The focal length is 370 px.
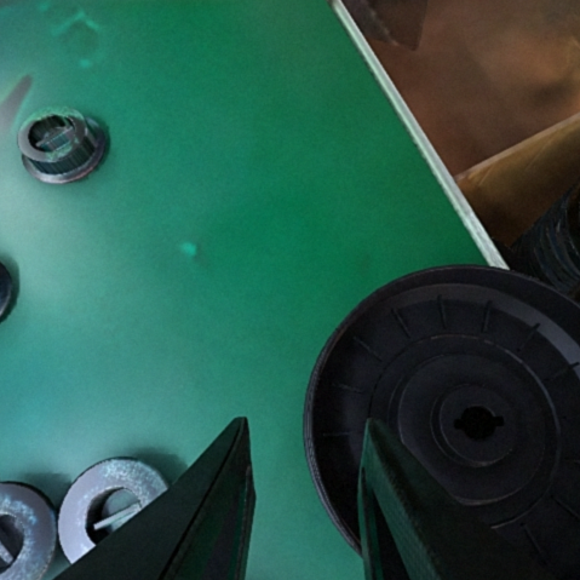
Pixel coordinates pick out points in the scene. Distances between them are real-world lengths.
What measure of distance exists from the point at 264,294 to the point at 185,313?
5.1cm

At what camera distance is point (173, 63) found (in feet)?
1.048

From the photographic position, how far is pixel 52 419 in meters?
0.208

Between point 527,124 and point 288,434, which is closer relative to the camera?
point 288,434

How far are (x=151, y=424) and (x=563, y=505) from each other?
20.5 centimetres

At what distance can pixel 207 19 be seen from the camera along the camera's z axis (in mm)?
337

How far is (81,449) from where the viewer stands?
7.88 inches

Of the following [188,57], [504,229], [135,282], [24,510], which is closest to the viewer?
[24,510]

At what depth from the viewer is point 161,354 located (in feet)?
0.729

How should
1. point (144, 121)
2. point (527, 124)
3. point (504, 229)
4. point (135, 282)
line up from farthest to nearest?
point (527, 124) → point (504, 229) → point (144, 121) → point (135, 282)

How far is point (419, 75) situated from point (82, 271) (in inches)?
55.10

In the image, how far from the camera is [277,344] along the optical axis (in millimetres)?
222

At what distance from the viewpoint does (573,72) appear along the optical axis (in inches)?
52.07

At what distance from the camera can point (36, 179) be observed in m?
0.279

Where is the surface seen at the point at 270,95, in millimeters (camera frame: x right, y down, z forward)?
(-14, -139, 303)

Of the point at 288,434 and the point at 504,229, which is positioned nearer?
the point at 288,434

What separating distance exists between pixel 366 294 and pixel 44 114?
25.3 centimetres

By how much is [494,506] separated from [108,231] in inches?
10.67

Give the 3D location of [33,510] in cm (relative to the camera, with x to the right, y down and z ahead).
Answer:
(-13.1, 11.4, 17.4)

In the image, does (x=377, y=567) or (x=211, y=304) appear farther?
(x=211, y=304)

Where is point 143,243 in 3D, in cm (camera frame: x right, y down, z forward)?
(-9.7, -2.6, 25.5)

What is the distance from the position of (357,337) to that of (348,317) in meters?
0.022

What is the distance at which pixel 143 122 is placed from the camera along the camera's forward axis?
11.68 inches
